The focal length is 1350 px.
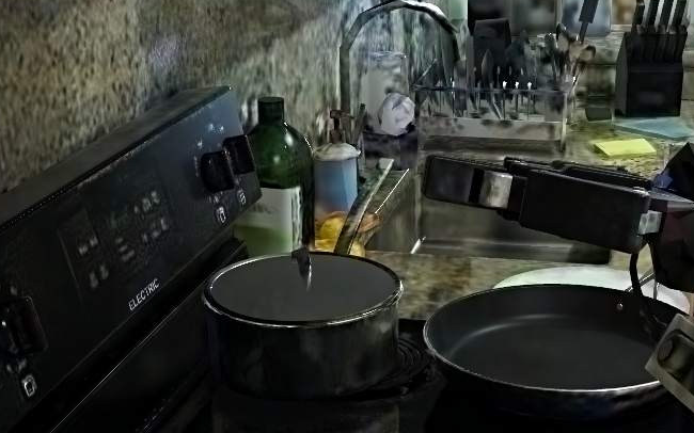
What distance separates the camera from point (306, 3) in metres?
2.188

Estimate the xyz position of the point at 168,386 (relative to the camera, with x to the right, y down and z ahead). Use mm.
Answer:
(-188, 180, 1447)

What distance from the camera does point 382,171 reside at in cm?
174.6

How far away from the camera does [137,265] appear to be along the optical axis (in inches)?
52.17

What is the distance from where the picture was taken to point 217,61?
1800 millimetres

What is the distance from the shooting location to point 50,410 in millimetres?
1229

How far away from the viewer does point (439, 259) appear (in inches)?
81.12

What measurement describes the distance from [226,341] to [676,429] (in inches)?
18.95

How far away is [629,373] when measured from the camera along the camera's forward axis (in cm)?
148.3

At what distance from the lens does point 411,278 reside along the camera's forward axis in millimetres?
1981

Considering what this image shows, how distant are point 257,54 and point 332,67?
0.415 metres

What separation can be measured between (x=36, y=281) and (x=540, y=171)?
2.093 ft

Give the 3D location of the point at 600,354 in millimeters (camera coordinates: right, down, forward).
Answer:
(291, 159, 1536)

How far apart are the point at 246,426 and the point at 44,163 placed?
13.39 inches

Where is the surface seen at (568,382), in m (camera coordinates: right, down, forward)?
(0.242, 0.182, 1.464)

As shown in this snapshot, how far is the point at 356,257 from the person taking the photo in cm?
158.0
